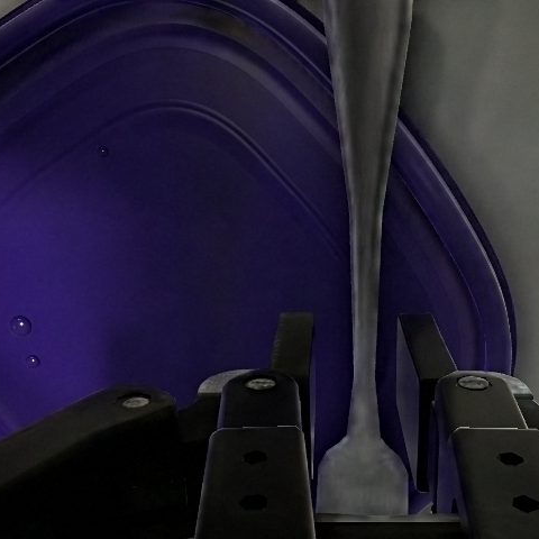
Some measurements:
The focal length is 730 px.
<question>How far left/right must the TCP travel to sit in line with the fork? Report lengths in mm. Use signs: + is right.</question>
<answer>+6</answer>
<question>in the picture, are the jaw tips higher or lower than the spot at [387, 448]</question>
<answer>higher</answer>
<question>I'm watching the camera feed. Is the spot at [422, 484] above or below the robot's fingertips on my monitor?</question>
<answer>below</answer>
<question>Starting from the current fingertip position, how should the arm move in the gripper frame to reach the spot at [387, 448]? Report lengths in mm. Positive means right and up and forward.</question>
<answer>+10, -38, +28</answer>
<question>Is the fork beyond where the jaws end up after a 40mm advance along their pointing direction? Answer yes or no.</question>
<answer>no</answer>
